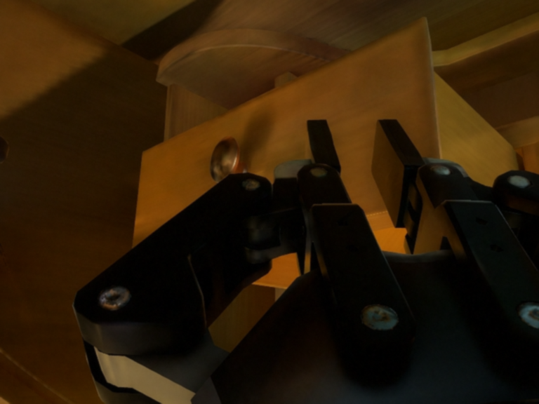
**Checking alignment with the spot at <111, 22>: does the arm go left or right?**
left

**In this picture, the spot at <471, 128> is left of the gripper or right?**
right

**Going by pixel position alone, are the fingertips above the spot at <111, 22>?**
no

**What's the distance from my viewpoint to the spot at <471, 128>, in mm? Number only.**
258

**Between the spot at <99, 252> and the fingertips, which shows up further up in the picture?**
the fingertips

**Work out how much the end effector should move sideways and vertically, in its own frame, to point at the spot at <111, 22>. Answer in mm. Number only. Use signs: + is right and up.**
(-166, -17)

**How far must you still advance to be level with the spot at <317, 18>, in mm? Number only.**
299

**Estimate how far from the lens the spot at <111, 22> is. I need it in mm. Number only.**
440

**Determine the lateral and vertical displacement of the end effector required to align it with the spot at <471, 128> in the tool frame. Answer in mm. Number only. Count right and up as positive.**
(81, -28)

